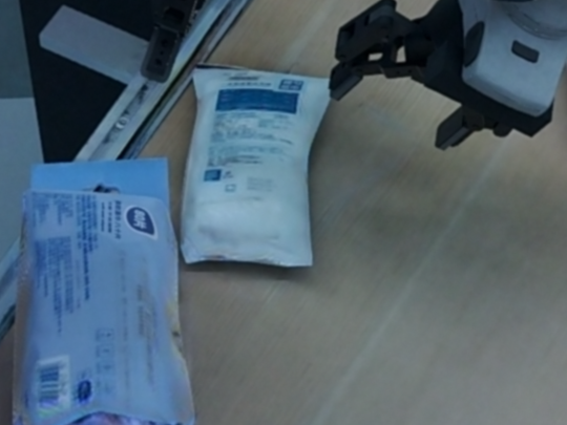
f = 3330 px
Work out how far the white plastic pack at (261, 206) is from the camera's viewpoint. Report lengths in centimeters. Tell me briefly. It's about 248 centimetres away.
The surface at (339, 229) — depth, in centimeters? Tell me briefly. The depth is 251 centimetres.
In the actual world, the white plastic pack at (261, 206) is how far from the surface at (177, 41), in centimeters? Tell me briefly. ~14 centimetres
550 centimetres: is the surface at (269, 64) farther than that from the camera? no
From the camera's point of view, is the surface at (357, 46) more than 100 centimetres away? yes
